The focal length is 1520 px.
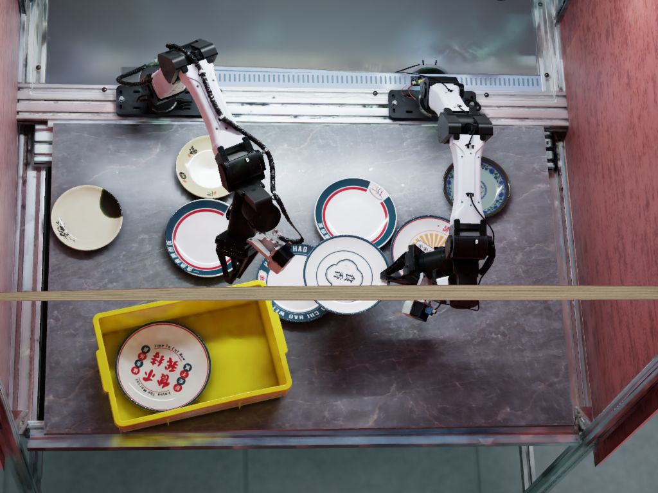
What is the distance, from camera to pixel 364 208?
332.6 cm

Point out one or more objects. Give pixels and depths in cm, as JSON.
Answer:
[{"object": "cream plate", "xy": [78, 226], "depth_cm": 324.4}, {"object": "white plate", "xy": [155, 367], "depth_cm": 313.7}]

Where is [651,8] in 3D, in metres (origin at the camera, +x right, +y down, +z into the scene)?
(0.609, -0.451, 2.869)

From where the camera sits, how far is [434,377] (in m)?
3.20

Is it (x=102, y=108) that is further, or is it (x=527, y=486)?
(x=527, y=486)

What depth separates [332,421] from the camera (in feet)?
10.32

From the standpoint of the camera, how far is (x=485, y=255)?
2.98 metres

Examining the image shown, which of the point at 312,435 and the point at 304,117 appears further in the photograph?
the point at 304,117

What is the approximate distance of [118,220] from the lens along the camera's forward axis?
3247mm

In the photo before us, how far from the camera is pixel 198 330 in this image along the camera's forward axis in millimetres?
3182

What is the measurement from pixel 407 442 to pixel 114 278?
0.71 metres

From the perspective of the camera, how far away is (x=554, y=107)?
11.425ft

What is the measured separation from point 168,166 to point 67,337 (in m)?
0.44

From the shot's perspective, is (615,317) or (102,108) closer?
(615,317)

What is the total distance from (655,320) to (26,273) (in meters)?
1.33

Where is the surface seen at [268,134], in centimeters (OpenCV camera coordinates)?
(-13.4, -24.9, 337.6)

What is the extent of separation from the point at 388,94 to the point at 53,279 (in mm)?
859

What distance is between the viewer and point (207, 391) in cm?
313.5
